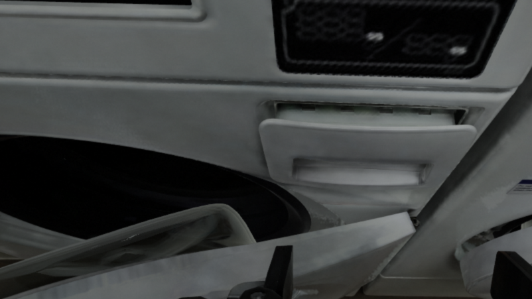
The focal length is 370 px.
> lateral delta fingertips to the point at (313, 152)
left: 0.036 metres
> Determine whether the point at (69, 0) is within 0.09 metres of the end-effector fingertips.
no
> Is the point at (313, 152) beyond where the jaws end up after a 0.2 metres advance along their pointing direction?
no
